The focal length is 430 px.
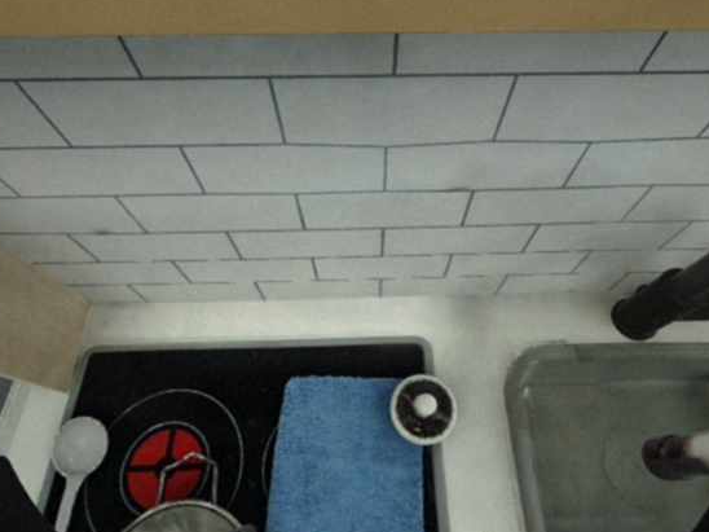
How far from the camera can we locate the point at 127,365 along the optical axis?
1.121ft

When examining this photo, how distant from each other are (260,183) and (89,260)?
0.158 metres

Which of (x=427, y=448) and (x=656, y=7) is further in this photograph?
(x=427, y=448)

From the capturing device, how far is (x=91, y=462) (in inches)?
12.14

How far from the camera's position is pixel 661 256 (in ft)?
1.007

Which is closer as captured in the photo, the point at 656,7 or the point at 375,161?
the point at 656,7

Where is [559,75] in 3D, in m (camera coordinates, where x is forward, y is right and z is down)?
(0.168, 0.083, -0.077)

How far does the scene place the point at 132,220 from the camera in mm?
260

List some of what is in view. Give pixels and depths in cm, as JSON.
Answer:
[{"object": "grey ladle", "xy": [83, 445], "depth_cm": 31.4}, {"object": "blue cloth", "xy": [326, 497], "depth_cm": 28.8}]

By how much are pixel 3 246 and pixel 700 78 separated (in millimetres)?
388

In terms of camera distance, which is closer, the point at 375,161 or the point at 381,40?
the point at 381,40

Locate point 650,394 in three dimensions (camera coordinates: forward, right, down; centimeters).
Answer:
(38.3, 27.3, 11.8)

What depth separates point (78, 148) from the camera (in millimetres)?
205

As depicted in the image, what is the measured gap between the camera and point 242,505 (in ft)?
0.967

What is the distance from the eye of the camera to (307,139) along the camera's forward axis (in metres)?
0.200

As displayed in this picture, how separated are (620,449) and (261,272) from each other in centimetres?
34.0

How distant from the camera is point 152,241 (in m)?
0.281

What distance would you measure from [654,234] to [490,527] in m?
0.226
